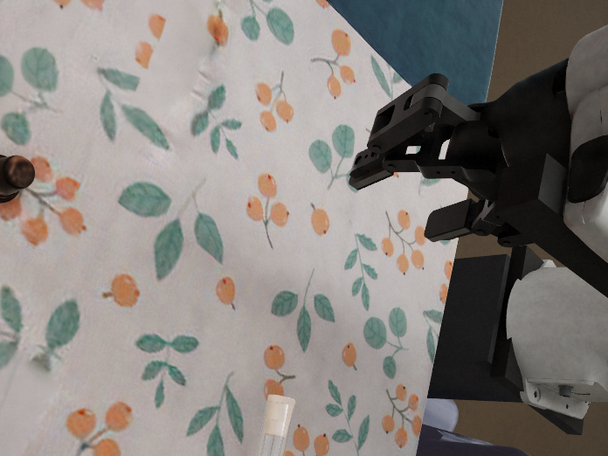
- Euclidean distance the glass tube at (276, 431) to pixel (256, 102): 11 in.
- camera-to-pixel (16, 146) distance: 21 in.
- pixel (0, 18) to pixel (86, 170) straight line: 5 in.
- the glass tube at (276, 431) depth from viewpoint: 22 in.
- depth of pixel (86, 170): 23 in.
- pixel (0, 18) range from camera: 21 in.
